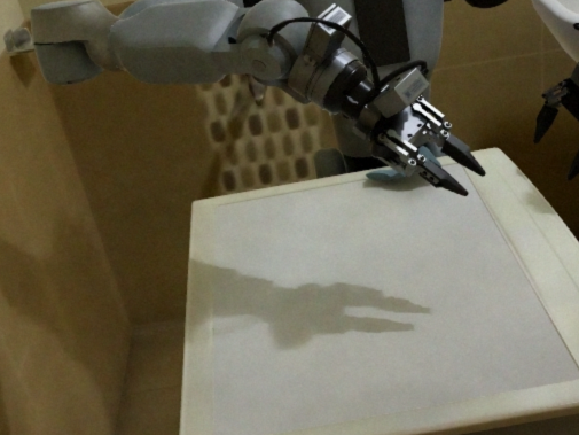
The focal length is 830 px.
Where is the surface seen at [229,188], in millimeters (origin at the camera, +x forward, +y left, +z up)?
(2264, 163, 78)

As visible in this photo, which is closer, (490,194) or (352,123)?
(490,194)

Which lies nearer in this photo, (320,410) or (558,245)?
(320,410)

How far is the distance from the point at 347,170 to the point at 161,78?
55.4 cm

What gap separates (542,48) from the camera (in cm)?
210.8

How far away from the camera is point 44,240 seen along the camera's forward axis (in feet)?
6.069

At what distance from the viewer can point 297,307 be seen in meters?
1.069

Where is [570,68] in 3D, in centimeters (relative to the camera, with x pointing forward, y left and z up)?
(213.8, -73.2, 38.8)

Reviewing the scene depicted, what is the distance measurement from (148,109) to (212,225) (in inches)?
36.95

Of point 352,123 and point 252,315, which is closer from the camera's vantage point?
point 252,315

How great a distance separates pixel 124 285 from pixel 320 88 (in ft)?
5.115

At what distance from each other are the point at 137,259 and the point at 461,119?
98.5 cm

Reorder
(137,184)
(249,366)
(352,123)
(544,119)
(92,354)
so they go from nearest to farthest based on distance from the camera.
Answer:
(249,366) → (544,119) → (352,123) → (92,354) → (137,184)

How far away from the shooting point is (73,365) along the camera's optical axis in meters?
1.897

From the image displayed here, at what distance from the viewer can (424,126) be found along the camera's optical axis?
3.210 ft

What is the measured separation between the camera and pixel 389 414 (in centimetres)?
87.7

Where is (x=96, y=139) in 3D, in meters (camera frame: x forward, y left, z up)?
(2.174, 0.504, 0.204)

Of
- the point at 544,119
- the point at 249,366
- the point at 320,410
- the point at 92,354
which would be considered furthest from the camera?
the point at 92,354

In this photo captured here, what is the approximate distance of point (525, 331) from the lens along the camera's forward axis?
0.958 m

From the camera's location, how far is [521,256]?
42.62 inches

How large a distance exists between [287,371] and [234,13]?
45.5cm

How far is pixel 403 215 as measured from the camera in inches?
48.06

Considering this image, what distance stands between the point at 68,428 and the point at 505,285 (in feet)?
3.678
